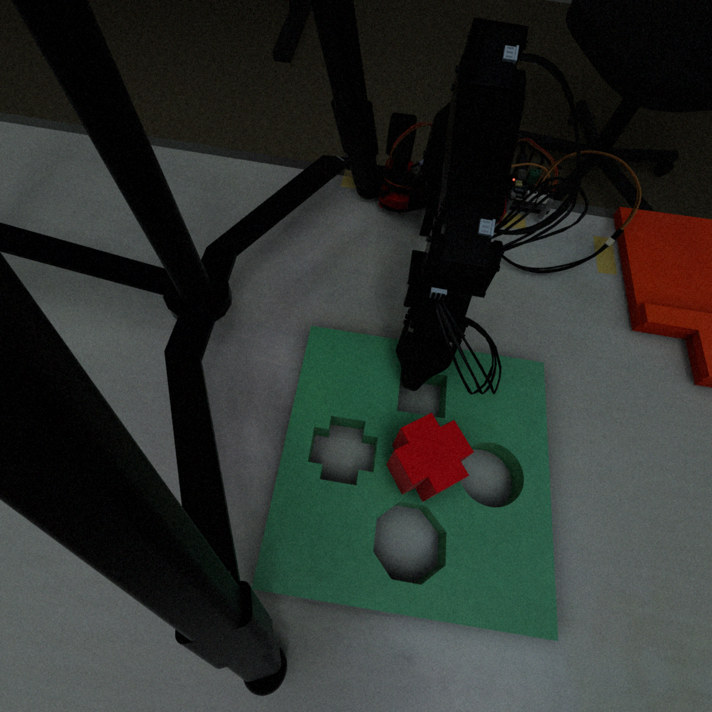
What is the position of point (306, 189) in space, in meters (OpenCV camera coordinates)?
(-0.036, -0.121, 0.308)

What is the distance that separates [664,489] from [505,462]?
0.114 metres

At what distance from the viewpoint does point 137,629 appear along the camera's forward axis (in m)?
0.244

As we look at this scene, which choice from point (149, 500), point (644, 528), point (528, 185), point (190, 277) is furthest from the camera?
point (528, 185)

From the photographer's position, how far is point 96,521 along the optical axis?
0.086 m

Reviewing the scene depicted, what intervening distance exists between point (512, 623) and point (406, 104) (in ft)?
5.796

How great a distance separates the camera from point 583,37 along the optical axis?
3.469 ft

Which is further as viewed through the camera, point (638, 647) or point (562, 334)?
point (562, 334)

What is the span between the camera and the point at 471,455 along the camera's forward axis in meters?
0.298

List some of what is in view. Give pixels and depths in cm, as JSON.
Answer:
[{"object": "green board", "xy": [308, 546], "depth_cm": 24.7}, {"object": "red cross block", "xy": [441, 450], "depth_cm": 23.2}]

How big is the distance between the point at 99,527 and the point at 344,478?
210 millimetres

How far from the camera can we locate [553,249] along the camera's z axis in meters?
0.384

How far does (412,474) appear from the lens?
22.6cm

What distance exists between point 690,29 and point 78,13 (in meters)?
1.465

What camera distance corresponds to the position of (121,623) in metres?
0.245

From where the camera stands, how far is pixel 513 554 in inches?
9.89

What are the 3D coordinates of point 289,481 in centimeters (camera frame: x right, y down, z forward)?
(-4.1, 7.8, 26.2)

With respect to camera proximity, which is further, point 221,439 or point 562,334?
point 562,334
